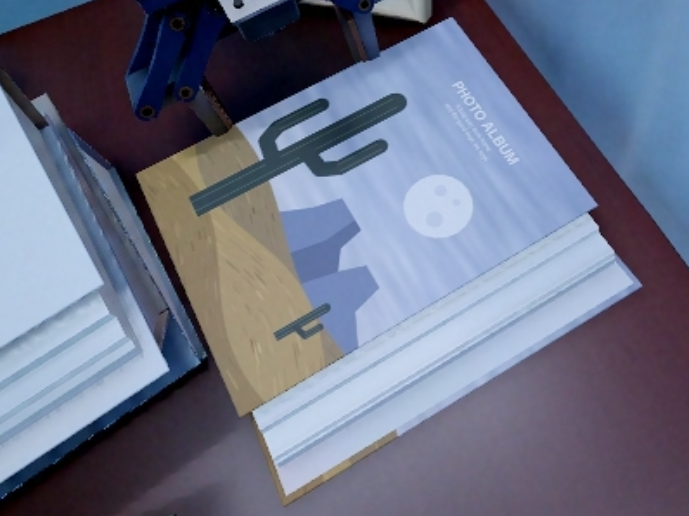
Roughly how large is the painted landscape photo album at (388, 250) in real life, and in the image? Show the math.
True size ≈ 17.6 cm
Edges: (207, 341), (565, 162)
Size in the image = √((565 - 207)² + (341 - 162)²) = 400 px
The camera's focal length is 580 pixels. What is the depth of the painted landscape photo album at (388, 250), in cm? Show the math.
Distance from the camera = focal length · true size / size in the image = 580 · 17.6 / 400 = 25.5 cm
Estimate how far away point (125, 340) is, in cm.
20.5
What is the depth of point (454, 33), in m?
0.305
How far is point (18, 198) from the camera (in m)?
0.212
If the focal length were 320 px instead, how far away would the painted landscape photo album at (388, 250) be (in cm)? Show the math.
Distance from the camera = focal length · true size / size in the image = 320 · 17.6 / 400 = 14.1 cm
